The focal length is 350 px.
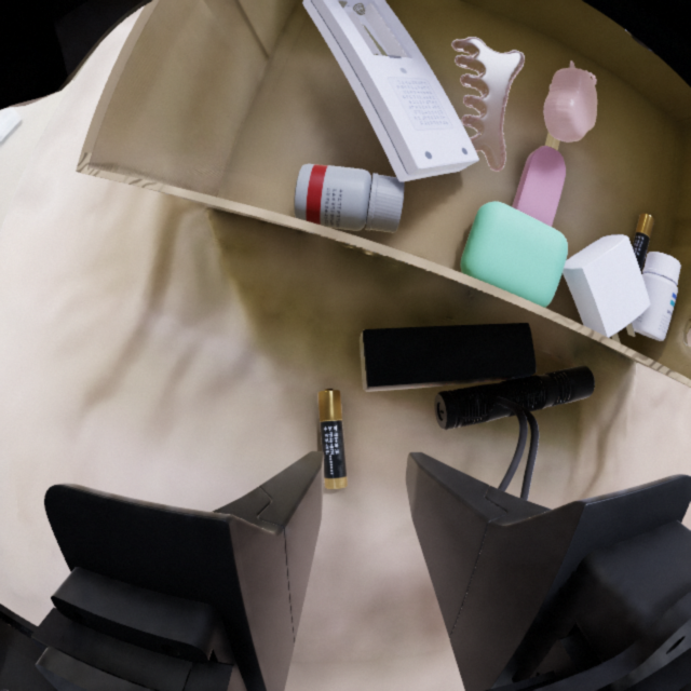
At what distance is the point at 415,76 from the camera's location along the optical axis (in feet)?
0.43

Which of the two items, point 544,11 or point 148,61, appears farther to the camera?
point 544,11

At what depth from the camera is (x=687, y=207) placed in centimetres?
13.6

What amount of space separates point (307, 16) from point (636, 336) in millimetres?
285

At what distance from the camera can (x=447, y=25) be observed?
139 millimetres

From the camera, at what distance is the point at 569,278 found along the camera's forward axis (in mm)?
156

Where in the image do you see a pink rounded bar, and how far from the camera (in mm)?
[537, 178], 148 mm

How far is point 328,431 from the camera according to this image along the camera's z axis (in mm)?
149

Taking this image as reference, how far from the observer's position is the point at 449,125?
0.14 m

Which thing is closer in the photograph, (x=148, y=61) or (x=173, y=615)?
(x=173, y=615)

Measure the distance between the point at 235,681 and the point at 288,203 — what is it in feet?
0.62

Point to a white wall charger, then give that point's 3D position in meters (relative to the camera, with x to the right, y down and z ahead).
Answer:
[601,286], at (0.129, -0.030, 0.142)

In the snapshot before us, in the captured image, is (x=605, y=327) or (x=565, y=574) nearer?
(x=565, y=574)

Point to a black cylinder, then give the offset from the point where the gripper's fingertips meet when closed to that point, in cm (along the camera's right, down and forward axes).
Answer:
(509, 394), offset (6.9, -1.6, 4.5)

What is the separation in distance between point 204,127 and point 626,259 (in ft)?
0.72

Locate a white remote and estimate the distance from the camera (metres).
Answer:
[351, 26], 0.118 metres

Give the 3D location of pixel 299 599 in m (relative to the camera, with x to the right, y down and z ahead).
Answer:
(-0.010, 0.057, 0.064)

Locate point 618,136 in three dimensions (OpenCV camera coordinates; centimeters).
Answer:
(16.8, -12.9, 14.3)

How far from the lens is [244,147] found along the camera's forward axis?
169 mm

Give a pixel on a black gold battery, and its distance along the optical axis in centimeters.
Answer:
(334, 423), 14.9 centimeters

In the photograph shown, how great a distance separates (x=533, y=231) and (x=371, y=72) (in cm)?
10.5

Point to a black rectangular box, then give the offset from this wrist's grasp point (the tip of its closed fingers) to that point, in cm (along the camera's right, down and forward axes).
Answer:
[379, 349], offset (0.8, -3.7, 4.4)

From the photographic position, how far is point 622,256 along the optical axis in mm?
137
